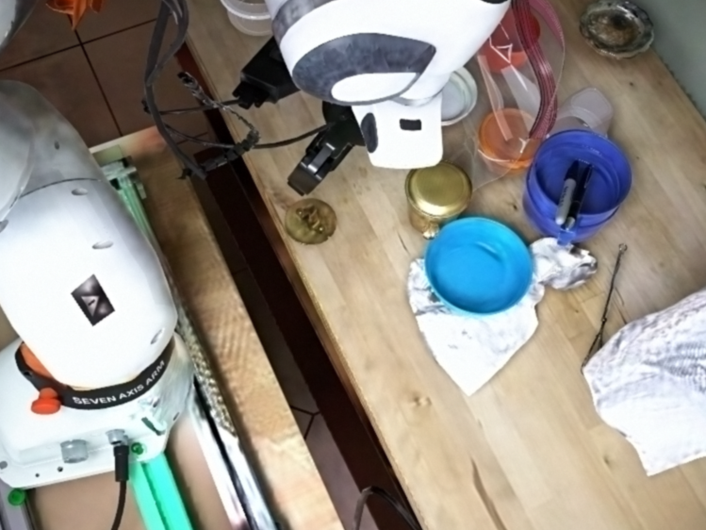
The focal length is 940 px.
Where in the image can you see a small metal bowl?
(624, 25)

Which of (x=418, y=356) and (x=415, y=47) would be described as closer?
(x=415, y=47)

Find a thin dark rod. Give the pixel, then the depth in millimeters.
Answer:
[610, 294], 1031 millimeters

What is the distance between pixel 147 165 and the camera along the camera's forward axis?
3.751ft

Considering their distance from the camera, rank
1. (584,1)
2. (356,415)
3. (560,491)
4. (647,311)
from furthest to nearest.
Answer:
(356,415) > (584,1) > (647,311) > (560,491)

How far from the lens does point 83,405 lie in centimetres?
85.6

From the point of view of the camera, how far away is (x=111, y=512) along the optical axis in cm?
95.8

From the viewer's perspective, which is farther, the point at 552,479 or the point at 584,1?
the point at 584,1

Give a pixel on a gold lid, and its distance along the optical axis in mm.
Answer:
(314, 229), 1054 mm

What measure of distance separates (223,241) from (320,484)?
1130mm

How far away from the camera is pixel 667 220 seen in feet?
3.555

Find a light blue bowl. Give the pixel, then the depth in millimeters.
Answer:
[466, 251], 1048 millimeters

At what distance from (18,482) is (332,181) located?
0.465 metres

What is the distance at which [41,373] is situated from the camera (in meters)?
0.833

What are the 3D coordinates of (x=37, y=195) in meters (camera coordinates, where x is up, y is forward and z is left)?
(0.047, 0.638, 0.215)

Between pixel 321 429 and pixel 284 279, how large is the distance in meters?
0.310

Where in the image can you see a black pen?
[586, 173]

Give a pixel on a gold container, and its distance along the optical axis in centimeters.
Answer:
(434, 205), 100.1 centimeters

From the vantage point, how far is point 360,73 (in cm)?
68.6

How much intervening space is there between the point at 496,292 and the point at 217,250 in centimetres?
32.7

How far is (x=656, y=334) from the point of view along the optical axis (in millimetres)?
943

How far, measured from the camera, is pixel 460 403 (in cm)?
97.9

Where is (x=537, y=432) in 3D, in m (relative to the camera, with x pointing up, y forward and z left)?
(-0.173, 0.969, -0.191)
